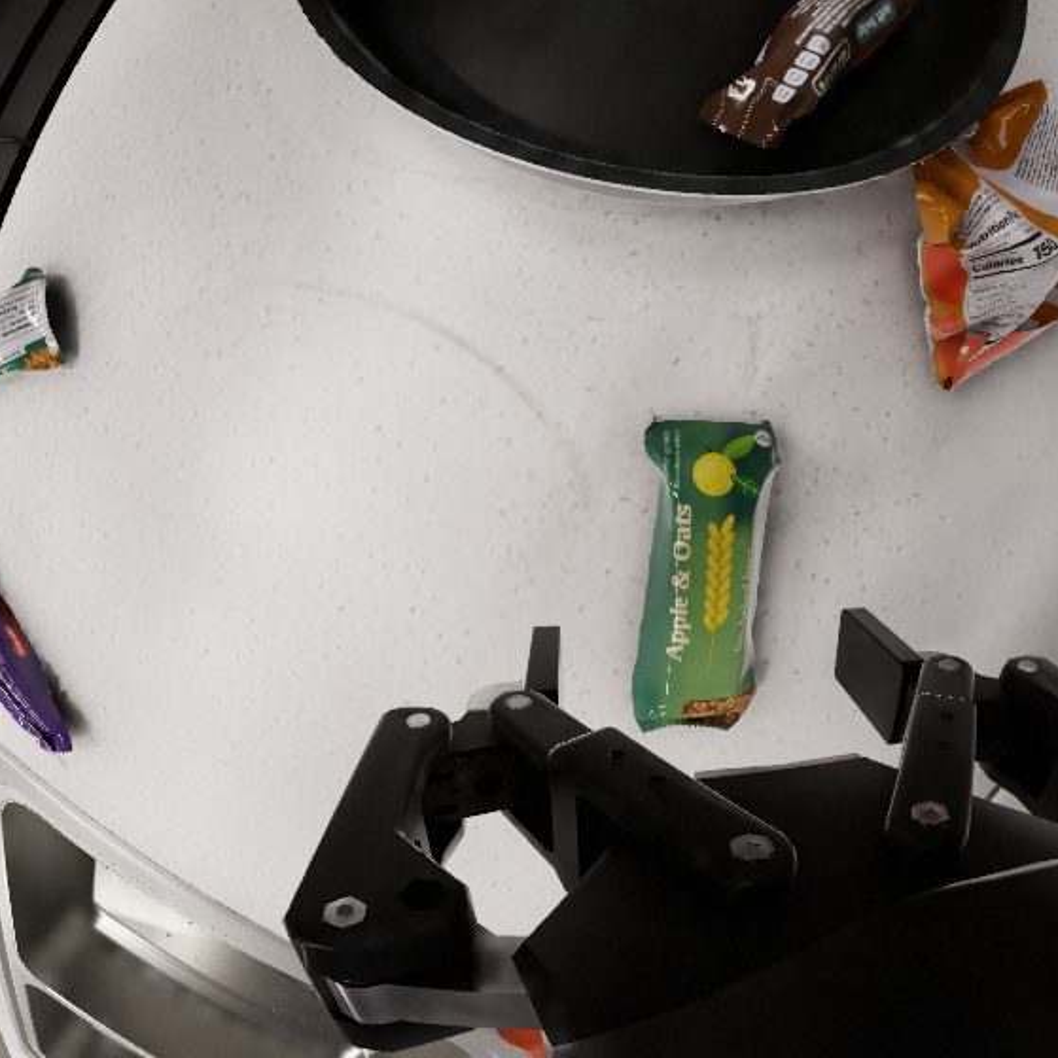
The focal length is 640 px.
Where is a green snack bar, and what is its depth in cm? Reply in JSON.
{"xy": [712, 521], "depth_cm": 22.2}
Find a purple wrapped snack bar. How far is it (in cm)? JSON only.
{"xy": [23, 703], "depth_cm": 24.5}
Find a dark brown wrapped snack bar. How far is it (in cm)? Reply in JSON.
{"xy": [839, 38], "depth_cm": 17.0}
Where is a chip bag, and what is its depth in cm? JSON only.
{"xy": [1011, 279], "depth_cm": 17.5}
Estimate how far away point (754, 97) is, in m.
0.185
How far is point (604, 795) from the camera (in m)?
0.083
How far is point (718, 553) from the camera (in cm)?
22.4
